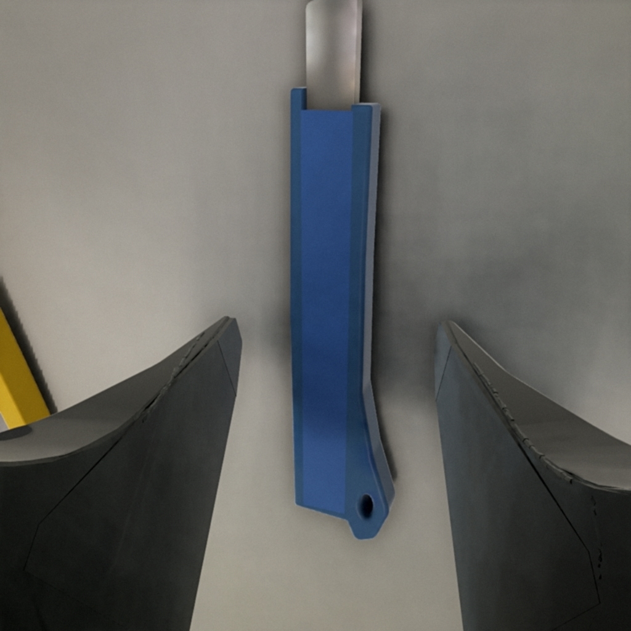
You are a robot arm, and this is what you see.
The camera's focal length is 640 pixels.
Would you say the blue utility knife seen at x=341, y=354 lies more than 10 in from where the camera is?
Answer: No
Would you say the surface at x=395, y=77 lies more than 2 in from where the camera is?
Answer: Yes
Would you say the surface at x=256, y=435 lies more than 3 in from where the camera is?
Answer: Yes
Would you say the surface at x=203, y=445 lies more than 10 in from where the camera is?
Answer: No
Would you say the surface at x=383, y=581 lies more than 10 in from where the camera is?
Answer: No
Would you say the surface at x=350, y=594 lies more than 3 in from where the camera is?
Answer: Yes
